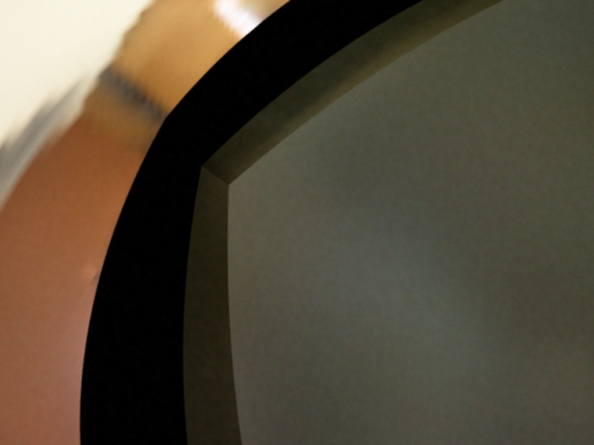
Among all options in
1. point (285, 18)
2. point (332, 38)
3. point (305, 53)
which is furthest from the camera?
point (285, 18)

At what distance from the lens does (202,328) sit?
28.5cm

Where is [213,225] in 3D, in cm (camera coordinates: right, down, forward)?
(-13.6, 0.5, 41.1)

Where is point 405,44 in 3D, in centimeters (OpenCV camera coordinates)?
(18.4, -30.3, 34.6)

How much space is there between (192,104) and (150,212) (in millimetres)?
693

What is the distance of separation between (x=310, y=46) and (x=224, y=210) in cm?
36.8

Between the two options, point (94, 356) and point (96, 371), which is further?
point (94, 356)

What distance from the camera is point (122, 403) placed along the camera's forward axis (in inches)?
11.41

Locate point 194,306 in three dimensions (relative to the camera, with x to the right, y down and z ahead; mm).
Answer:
(-127, 104, 294)

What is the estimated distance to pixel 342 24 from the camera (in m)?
0.41

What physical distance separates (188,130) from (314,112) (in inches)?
19.57

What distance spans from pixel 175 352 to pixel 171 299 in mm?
80

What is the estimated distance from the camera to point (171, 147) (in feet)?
2.66

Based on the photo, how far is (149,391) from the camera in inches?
9.97

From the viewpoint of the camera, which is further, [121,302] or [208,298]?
[121,302]

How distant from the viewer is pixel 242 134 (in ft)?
1.44

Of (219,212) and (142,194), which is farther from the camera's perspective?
(142,194)

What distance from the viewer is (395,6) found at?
322mm

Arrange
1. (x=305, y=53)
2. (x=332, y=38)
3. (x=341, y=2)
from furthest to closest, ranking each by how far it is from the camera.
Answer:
1. (x=341, y=2)
2. (x=305, y=53)
3. (x=332, y=38)

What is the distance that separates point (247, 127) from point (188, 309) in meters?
0.31

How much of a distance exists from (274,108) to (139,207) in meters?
0.57

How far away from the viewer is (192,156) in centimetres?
54.9

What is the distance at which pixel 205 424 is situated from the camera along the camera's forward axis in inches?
8.13
